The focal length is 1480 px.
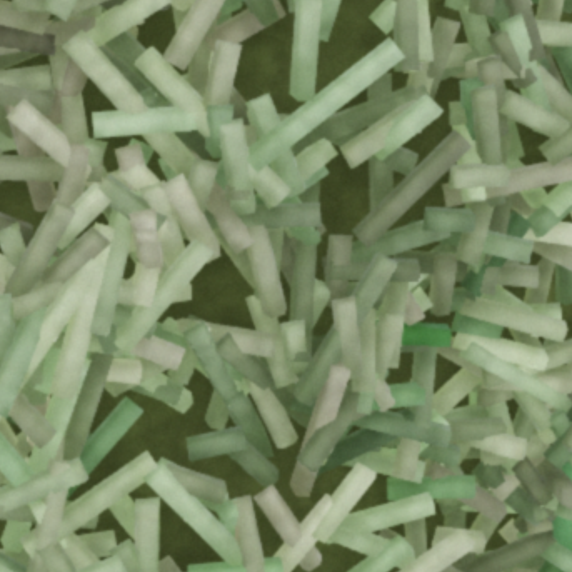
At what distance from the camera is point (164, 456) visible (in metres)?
0.110

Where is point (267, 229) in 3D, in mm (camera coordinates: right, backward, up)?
(-1, -104, 4)

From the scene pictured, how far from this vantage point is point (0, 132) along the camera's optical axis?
10.2 cm

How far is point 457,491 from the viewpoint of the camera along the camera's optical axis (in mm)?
115

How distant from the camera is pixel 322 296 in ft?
0.346

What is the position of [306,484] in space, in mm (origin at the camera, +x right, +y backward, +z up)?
(2, -111, -15)

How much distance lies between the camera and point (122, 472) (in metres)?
0.105

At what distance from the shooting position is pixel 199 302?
0.356ft

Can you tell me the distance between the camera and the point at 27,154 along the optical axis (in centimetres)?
10.0

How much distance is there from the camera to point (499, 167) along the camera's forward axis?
0.103 metres

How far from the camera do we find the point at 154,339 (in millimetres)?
103
